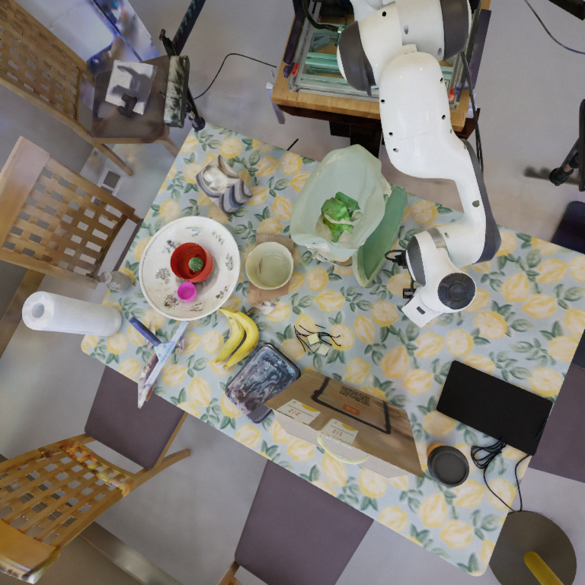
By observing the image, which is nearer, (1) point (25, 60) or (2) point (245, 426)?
(2) point (245, 426)

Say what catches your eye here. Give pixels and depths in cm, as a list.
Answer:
- brown paper bag [342,429]: 72.5 cm
- paper towel roll [55,319]: 95.4 cm
- beige bowl [282,258]: 114.0 cm
- chair [110,119]: 172.9 cm

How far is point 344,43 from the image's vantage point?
614 millimetres

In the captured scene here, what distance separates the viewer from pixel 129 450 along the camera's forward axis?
4.767 ft

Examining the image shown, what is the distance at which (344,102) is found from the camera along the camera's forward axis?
1138 mm

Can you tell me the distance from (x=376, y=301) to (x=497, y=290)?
0.333 metres

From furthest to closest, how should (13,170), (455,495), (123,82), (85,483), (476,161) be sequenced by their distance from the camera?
1. (123,82)
2. (85,483)
3. (13,170)
4. (455,495)
5. (476,161)

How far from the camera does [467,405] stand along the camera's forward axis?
0.983 metres

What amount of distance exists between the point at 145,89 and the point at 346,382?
158.3 cm

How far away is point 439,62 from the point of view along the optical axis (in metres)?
1.103

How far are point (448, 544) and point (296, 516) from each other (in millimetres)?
546

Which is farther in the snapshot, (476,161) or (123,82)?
(123,82)

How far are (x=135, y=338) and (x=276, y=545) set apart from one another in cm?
88.2

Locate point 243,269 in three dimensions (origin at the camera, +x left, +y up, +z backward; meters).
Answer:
(0.157, 0.074, -1.168)

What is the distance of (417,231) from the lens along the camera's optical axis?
108.9 centimetres

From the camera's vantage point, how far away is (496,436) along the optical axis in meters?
0.959

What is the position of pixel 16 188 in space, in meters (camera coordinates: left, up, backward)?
(0.899, 0.339, -1.187)

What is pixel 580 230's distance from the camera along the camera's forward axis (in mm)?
1698
